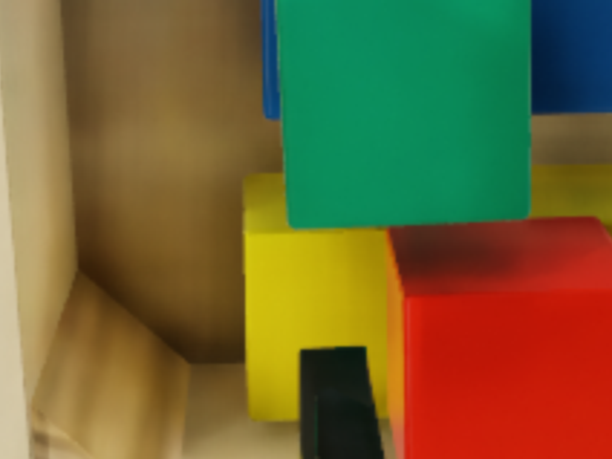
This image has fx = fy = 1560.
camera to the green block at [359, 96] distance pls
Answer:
About 7.1 inches from the camera.
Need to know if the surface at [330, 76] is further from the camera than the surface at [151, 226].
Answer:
No.
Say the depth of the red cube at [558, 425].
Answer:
Its depth is about 7.6 inches.
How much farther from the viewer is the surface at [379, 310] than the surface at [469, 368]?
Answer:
Around 1.2 inches deeper.
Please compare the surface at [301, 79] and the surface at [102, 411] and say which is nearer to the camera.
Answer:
The surface at [301, 79] sits closer.
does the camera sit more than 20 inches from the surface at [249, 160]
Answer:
No.
